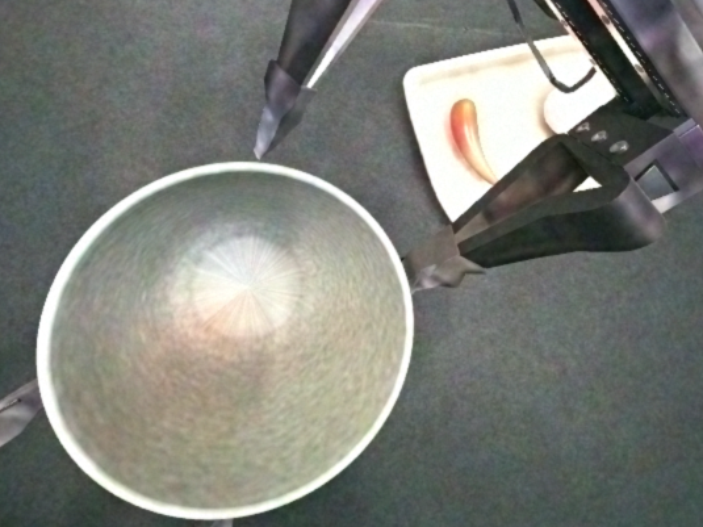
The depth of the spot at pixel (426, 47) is 11.2 in.
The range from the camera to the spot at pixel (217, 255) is 7.3 in.
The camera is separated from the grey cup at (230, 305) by 7.5 in.
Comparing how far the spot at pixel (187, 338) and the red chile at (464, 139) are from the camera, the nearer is the spot at pixel (187, 338).
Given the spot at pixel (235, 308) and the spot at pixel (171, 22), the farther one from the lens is the spot at pixel (171, 22).
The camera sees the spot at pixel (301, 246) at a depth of 7.5 in.
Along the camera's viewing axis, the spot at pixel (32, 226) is 9.3 in out.
